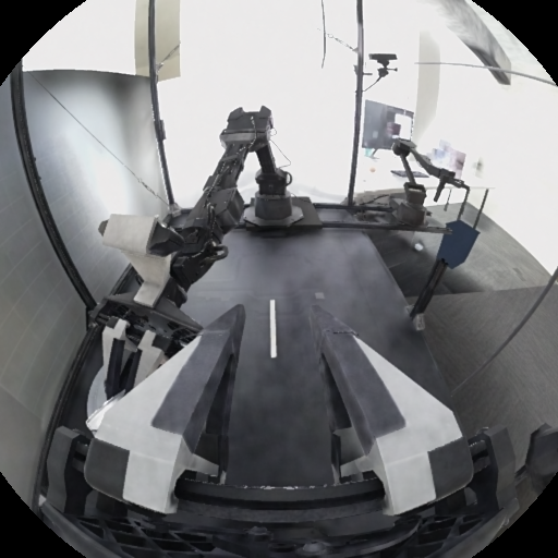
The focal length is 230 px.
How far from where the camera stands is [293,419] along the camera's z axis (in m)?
0.32

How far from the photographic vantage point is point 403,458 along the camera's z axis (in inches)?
1.45

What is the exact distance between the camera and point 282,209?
72.6 cm

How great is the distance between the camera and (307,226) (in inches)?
29.04

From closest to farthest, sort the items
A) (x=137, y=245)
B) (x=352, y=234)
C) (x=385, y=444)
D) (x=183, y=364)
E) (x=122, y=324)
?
(x=385, y=444), (x=183, y=364), (x=137, y=245), (x=122, y=324), (x=352, y=234)

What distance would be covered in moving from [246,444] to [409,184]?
95.6 centimetres

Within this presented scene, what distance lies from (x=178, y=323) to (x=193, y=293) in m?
0.35

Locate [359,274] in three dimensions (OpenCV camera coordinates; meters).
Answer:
(0.211, -0.013, 0.591)

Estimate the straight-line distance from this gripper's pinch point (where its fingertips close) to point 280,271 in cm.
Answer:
48.6

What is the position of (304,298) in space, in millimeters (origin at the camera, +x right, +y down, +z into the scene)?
(58, 43, 525)

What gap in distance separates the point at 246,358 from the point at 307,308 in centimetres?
17.2

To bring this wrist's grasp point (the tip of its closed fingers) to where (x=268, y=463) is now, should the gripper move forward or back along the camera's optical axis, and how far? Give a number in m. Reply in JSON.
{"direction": "forward", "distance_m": 0.148}

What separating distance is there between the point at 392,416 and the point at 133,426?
6.5 cm

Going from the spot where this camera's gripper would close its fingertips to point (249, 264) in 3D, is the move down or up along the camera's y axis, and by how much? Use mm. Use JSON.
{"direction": "up", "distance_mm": 54}

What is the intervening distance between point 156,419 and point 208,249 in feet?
0.83

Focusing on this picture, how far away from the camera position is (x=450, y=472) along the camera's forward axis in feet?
0.10

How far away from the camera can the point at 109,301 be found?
21.8 centimetres

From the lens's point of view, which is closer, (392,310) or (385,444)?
(385,444)

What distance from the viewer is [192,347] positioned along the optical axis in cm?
7.7

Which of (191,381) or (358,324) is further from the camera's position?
(358,324)

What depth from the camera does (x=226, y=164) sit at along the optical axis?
0.36 m

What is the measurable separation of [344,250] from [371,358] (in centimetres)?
64.0

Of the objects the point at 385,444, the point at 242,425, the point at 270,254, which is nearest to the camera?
the point at 385,444

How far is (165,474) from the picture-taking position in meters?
0.03

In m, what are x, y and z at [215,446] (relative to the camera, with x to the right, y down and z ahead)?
(-0.025, 0.065, 0.072)

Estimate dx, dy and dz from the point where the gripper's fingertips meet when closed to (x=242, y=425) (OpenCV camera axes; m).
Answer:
(-0.055, 0.211, 0.195)

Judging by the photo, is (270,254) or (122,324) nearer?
(122,324)
